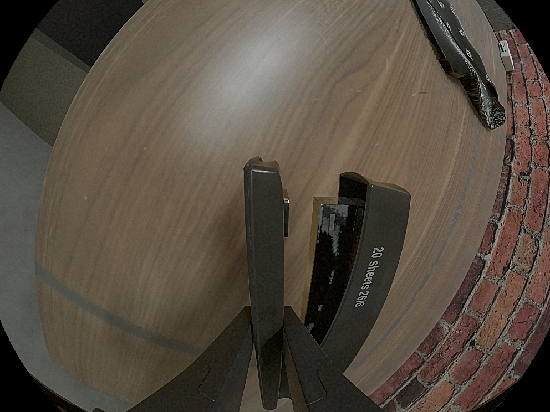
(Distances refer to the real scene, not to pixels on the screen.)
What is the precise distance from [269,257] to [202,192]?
0.312 ft

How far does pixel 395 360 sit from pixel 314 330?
46.3cm

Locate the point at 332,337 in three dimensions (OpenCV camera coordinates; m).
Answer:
(0.024, 0.055, 0.072)

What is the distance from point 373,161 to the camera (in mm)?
174

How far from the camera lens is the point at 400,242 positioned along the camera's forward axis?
0.207ft

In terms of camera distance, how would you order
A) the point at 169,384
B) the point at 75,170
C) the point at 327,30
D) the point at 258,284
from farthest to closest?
the point at 327,30, the point at 75,170, the point at 258,284, the point at 169,384

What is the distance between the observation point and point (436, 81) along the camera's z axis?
0.181 metres

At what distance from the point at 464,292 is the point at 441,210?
1.114 ft

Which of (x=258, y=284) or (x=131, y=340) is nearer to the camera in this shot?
(x=258, y=284)

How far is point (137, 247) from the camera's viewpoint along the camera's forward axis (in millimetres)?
132

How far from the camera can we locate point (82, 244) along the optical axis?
0.381ft

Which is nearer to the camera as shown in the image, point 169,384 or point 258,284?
point 169,384

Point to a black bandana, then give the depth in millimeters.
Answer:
[455, 58], 161 millimeters

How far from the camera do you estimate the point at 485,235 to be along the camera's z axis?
0.337 meters

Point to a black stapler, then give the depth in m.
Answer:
(351, 276), 0.066 m

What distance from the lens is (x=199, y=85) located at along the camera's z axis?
12.0 centimetres

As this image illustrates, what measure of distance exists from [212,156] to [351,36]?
171 mm

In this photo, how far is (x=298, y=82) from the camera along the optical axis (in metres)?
0.139

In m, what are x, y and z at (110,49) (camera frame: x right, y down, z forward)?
(-0.127, -0.120, 0.089)
